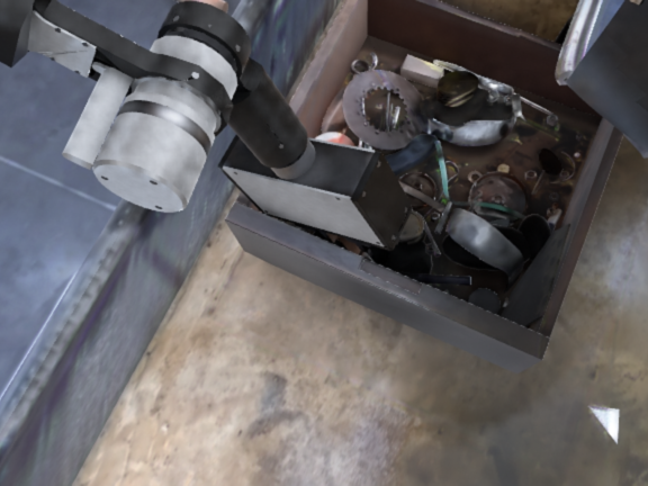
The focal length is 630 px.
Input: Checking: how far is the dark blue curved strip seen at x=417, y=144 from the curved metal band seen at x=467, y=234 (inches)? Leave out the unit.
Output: 4.9
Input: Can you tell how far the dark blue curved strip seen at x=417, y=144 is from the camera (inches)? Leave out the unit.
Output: 26.6
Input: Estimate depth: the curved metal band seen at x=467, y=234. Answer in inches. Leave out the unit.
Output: 23.9
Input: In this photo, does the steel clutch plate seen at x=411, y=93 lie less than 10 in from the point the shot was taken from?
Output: No
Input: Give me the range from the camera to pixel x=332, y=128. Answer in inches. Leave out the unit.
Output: 27.3
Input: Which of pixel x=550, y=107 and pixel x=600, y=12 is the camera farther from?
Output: pixel x=550, y=107
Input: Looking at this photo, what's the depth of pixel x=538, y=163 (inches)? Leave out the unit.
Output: 26.4
